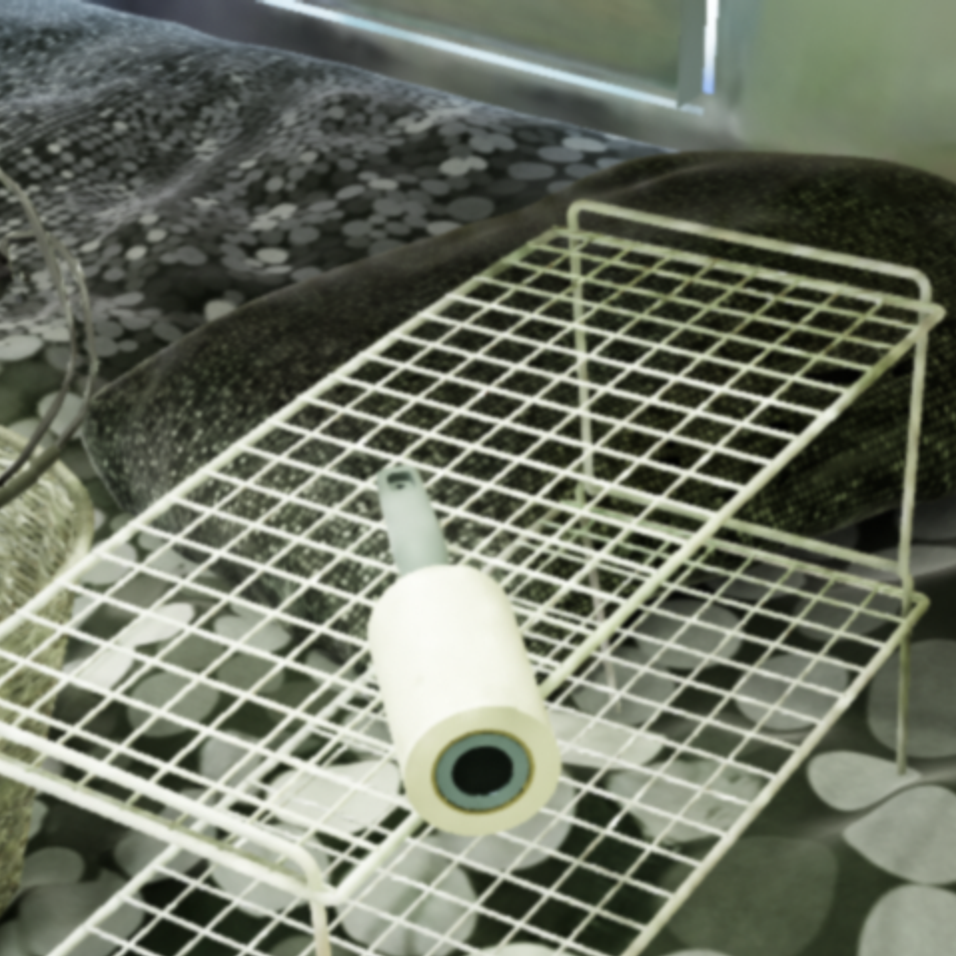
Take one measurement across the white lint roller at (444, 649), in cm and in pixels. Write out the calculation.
Actual size ≈ 6.1 cm
Edge pixels: (375, 672), (518, 625)
Size in pixels = √((518 - 375)² + (672 - 625)²) = 151 px
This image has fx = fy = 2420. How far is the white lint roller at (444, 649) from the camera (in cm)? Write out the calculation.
Distance from the camera = focal length × actual size / size in pixels = 2420 × 6.1 / 151 = 97.8 cm
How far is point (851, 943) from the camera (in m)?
1.329
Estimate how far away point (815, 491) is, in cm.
165.3
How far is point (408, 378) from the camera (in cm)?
166.9
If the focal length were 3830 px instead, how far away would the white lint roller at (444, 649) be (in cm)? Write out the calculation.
Distance from the camera = focal length × actual size / size in pixels = 3830 × 6.1 / 151 = 154.7 cm
